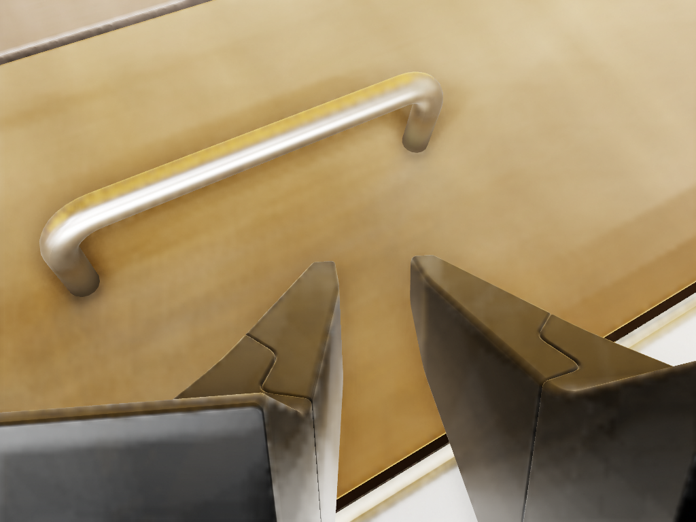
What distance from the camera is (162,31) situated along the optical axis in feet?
0.627

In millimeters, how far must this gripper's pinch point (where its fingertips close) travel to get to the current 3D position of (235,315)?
53

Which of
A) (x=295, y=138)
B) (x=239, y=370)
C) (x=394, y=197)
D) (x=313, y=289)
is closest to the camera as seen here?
(x=239, y=370)

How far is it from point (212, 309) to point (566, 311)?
0.311ft

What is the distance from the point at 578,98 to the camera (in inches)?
7.78

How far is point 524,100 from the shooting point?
19.5cm

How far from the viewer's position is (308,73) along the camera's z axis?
7.49 inches

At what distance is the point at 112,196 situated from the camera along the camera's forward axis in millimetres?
129

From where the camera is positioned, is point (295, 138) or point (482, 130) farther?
point (482, 130)

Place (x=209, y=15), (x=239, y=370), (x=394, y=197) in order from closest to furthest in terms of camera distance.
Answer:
1. (x=239, y=370)
2. (x=394, y=197)
3. (x=209, y=15)

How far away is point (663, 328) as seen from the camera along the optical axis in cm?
12.9

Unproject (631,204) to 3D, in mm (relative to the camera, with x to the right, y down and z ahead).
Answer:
(86, -17, 182)

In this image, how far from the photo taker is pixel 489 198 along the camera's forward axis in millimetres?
177

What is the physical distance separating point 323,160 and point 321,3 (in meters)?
0.063

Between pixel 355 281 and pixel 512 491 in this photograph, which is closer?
pixel 512 491

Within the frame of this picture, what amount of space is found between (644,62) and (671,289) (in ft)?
0.282

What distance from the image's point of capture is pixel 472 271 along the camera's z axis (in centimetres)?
16.6

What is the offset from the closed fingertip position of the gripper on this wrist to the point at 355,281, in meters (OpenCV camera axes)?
(-0.003, 0.001, 0.048)

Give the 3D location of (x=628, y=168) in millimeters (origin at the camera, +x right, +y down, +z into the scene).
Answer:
(87, -29, 187)

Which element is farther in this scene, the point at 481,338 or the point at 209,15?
the point at 209,15

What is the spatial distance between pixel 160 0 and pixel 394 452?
0.520 feet

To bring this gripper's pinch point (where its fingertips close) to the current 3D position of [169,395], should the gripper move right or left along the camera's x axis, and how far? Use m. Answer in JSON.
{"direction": "left", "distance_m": 0.047}

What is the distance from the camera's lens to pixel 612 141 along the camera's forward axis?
19.1 cm

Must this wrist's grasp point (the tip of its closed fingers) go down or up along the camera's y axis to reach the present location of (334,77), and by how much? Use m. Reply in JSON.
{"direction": "up", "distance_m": 0.063}

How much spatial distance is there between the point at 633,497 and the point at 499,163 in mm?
145

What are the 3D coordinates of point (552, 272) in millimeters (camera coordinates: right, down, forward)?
(57, 3, 169)

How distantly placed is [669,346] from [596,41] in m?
0.127
